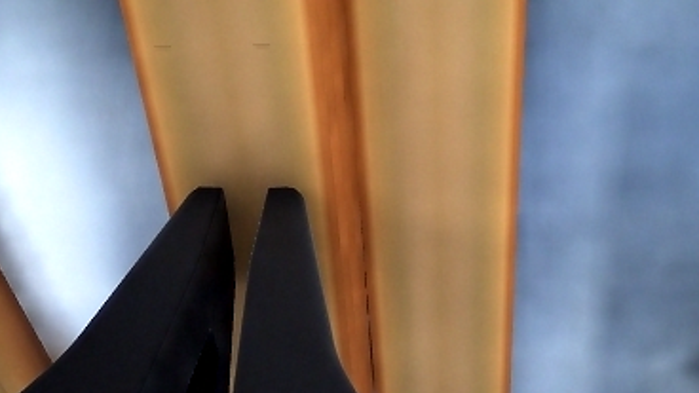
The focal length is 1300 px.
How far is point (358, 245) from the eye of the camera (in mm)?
153

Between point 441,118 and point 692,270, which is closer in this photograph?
point 441,118

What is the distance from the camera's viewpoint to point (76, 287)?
0.164 metres

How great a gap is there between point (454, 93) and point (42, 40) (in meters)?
0.043

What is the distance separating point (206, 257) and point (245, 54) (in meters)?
0.020

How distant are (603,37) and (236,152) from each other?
3.9 centimetres

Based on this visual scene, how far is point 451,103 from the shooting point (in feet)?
0.445

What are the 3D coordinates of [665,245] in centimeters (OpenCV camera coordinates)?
(3.8, 0.6, 15.5)

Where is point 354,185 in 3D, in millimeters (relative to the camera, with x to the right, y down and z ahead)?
(1, -1, 146)

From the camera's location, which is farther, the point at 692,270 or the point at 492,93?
the point at 692,270

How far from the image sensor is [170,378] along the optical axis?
11.1 centimetres

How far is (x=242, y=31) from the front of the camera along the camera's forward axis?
0.394 feet

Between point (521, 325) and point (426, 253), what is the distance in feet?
0.070

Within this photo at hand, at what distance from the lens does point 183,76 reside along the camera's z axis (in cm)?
12.4

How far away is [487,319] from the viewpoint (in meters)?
0.162

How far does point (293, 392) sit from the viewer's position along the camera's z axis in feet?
0.327

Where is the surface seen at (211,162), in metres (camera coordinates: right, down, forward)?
(-0.014, -0.003, 0.133)

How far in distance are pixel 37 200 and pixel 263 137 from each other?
36 mm

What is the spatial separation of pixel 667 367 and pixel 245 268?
2.44 inches

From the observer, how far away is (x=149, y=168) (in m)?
0.148
